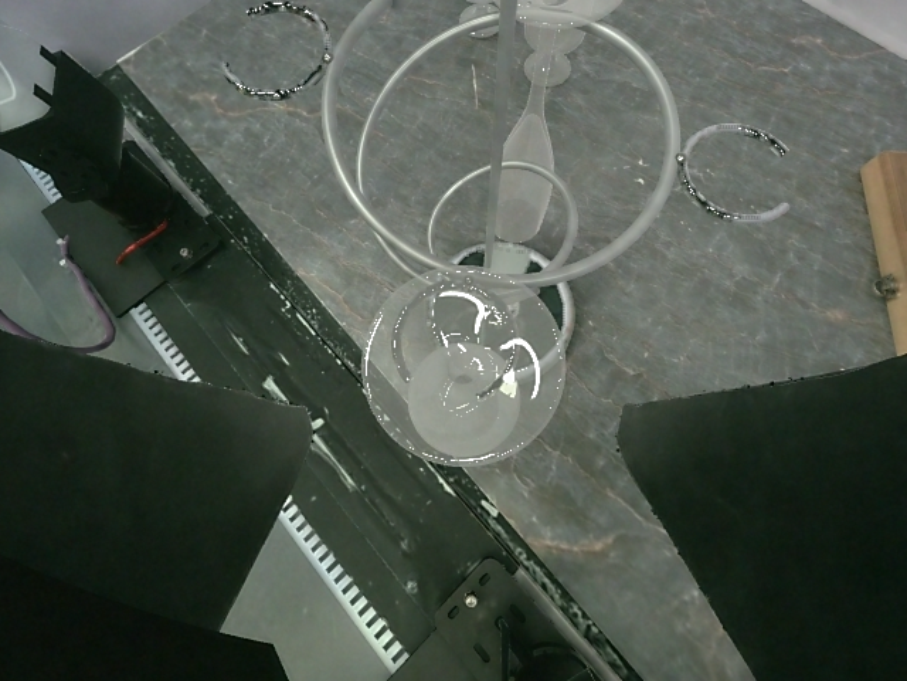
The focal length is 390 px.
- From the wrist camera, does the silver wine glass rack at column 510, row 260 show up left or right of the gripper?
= right
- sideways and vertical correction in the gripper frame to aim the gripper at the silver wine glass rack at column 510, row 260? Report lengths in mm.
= right 54, down 45
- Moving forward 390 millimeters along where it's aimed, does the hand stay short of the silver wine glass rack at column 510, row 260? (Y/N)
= N.
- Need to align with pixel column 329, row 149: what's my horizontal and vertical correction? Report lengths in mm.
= left 50, up 59
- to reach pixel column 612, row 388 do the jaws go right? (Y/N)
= Y.
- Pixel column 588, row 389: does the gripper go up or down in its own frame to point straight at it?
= down
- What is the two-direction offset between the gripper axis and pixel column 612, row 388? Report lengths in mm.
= right 149, down 148
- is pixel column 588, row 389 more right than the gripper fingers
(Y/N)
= Y.
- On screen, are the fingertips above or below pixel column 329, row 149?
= Below.
